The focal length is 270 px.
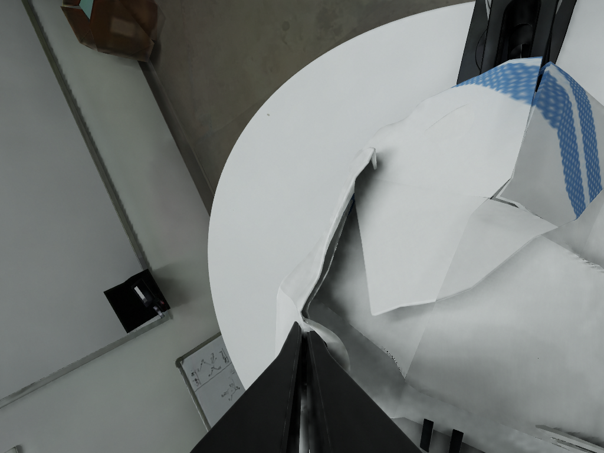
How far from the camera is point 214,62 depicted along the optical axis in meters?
1.453

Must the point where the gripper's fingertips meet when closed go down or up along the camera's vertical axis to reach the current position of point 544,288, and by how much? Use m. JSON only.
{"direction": "up", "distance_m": 0.026}

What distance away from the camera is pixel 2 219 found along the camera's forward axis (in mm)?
1014

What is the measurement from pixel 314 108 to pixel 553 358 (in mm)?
383

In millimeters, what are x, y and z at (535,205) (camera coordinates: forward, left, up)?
(81, -69, 6)

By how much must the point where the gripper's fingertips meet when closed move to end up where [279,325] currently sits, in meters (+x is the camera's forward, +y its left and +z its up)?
(0.006, 0.012, 0.001)

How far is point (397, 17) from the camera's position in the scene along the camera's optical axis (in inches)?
36.17

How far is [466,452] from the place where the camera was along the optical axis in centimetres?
13.2

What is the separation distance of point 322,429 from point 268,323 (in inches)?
21.50

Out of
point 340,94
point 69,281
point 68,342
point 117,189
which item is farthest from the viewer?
point 117,189

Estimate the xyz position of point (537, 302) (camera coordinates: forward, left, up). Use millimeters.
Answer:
(92, -79, -26)

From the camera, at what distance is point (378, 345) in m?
0.108

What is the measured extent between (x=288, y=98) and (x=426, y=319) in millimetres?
404

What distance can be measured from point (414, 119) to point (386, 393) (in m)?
0.122

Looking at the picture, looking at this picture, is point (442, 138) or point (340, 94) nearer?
point (442, 138)

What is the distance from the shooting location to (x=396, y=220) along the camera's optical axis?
0.103m

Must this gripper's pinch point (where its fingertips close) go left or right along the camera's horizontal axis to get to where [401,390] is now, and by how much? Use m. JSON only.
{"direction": "right", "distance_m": 0.041}

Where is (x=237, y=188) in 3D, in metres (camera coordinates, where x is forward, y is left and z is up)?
(0.536, 0.126, 0.074)

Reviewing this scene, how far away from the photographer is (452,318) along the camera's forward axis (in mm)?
93

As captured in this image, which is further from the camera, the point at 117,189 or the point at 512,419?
the point at 117,189

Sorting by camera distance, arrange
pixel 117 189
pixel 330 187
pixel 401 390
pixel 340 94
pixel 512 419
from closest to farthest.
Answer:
1. pixel 512 419
2. pixel 401 390
3. pixel 340 94
4. pixel 330 187
5. pixel 117 189

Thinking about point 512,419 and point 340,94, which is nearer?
point 512,419

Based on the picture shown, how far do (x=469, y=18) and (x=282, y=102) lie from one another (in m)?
0.251

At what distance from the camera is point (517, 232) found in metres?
0.086

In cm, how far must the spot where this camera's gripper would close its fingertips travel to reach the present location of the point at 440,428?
8.7

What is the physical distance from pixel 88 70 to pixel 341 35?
1366mm

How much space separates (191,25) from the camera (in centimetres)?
148.4
